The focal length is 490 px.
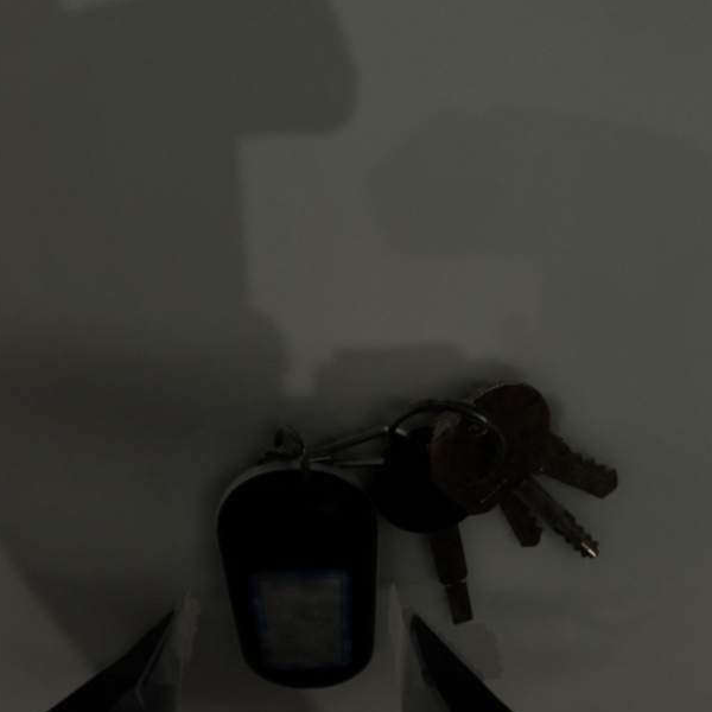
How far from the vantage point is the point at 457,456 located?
9.7 centimetres

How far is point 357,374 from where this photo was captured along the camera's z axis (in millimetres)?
101

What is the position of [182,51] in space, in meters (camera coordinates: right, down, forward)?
(-0.034, -0.062, 0.080)

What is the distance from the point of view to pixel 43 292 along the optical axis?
0.295ft

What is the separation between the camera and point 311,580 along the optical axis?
3.87 inches

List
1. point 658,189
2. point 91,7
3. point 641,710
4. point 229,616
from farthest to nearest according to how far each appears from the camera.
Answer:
point 641,710 > point 229,616 > point 658,189 > point 91,7

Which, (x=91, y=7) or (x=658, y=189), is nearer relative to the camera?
(x=91, y=7)

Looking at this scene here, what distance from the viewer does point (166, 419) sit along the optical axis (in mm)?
100

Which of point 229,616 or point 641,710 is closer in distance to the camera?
point 229,616

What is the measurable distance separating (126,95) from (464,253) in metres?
0.08

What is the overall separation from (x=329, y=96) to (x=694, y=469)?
5.43 inches

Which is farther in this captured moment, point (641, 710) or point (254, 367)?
point (641, 710)

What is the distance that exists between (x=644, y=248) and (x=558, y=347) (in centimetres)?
3.3

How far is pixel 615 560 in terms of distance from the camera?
12.3cm

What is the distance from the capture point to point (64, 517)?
105 millimetres

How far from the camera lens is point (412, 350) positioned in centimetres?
10.1

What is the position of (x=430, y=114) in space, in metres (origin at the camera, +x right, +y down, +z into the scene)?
(0.015, -0.048, 0.088)

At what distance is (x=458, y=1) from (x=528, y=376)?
8.3 centimetres

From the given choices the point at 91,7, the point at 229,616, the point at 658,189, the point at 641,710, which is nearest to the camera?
the point at 91,7

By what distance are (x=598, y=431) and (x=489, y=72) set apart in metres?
0.09

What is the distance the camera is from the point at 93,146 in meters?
0.08

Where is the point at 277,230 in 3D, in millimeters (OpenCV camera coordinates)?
(-15, -25, 92)

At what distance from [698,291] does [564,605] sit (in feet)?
0.32
